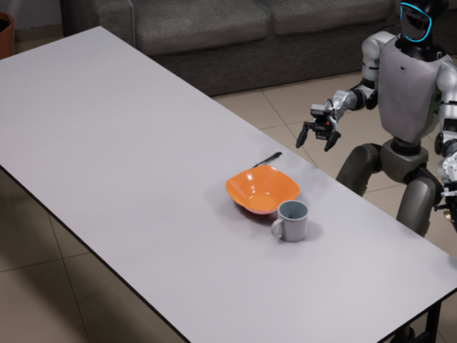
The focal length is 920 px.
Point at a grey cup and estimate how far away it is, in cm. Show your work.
Location: (290, 222)
Edges: (285, 241), (298, 200)
Size in pixels = √((298 − 285)² + (241 − 200)²) = 43 px
Real size ≈ 11.7 cm
Distance from the camera = focal length × real size / size in pixels = 920 × 11.7 / 43 = 250.3 cm
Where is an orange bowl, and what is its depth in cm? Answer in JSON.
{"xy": [249, 186], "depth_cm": 267.9}
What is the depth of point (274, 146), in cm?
288.9
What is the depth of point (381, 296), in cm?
235.7
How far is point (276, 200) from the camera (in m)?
2.657
